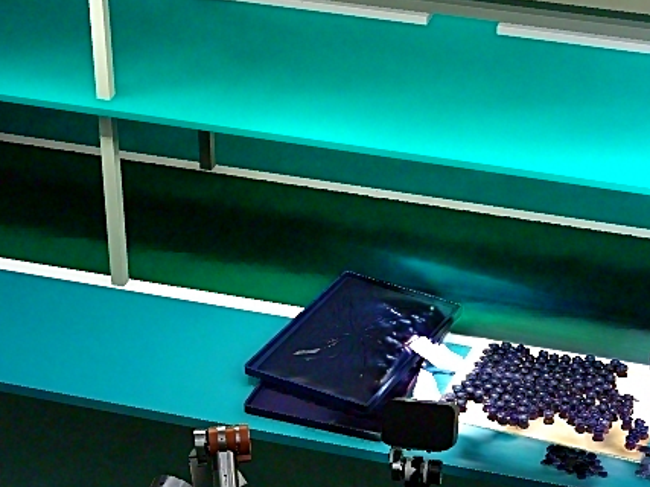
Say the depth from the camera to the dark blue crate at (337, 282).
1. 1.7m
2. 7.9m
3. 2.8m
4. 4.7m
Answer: 4. 4.7m
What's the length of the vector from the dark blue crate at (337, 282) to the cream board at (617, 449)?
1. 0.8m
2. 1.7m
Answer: 1. 0.8m
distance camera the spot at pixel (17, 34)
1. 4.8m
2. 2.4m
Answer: 1. 4.8m
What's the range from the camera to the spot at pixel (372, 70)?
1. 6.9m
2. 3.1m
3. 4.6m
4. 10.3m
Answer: 3. 4.6m
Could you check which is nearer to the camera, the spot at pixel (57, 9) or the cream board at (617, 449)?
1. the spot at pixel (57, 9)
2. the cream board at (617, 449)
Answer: 2. the cream board at (617, 449)
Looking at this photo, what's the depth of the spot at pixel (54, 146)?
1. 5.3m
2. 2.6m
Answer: 1. 5.3m
